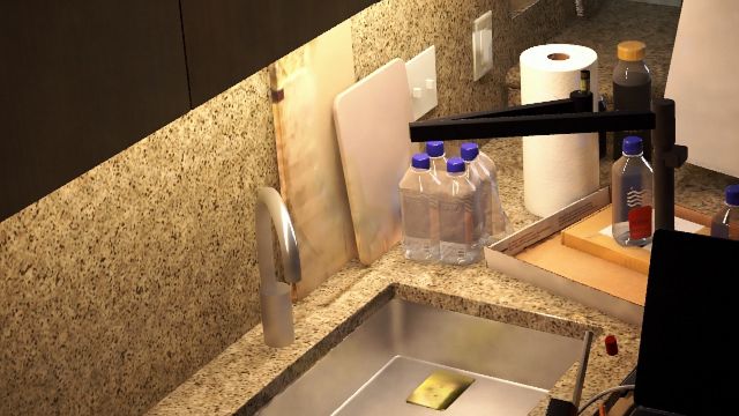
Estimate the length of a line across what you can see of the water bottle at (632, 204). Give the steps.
Actual size: about 15.2 cm
Endpoints: (632, 156), (632, 246)
Apparent size = 246 - 156 = 90 px
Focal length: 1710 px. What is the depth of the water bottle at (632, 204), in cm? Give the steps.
Depth = focal length * actual size / apparent size = 1710 * 15.2 / 90 = 288.8 cm
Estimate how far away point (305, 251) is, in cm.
275.8
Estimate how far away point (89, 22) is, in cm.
177.5
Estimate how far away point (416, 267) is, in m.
2.854
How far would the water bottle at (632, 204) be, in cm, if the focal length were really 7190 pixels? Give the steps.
Depth = focal length * actual size / apparent size = 7190 * 15.2 / 90 = 1214.3 cm
